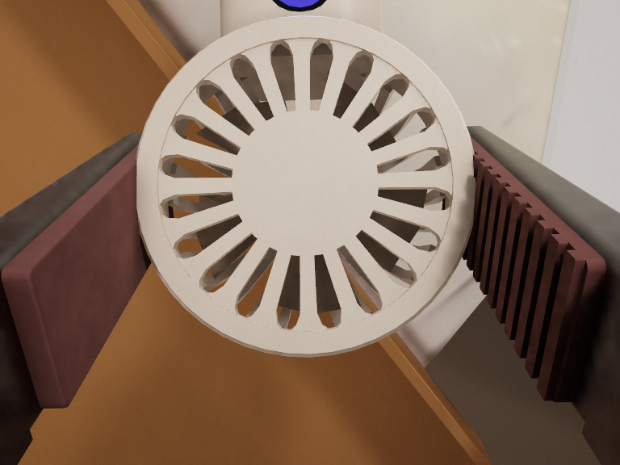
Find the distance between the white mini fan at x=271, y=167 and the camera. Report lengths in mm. 90
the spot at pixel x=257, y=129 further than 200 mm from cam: No.
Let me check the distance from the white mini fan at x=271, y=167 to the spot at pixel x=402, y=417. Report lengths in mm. 181
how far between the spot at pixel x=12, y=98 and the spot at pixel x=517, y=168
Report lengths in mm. 225
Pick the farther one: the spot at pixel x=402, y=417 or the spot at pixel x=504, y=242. spot at pixel x=402, y=417
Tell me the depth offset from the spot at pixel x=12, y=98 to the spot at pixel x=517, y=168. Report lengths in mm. -148
